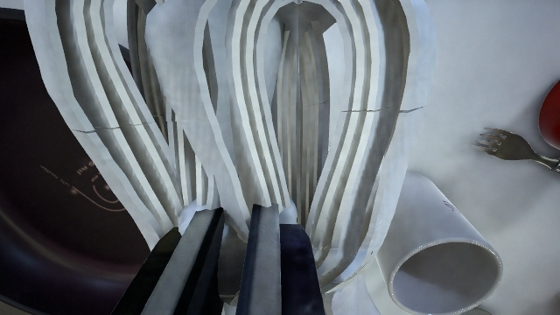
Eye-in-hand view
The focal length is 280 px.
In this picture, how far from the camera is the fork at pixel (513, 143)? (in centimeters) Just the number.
26.1

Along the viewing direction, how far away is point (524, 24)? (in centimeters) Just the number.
22.0

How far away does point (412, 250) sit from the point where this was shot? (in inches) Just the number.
7.7

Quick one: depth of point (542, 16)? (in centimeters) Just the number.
21.8

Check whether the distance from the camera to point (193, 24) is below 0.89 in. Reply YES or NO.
NO

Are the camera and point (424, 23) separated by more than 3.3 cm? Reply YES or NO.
YES

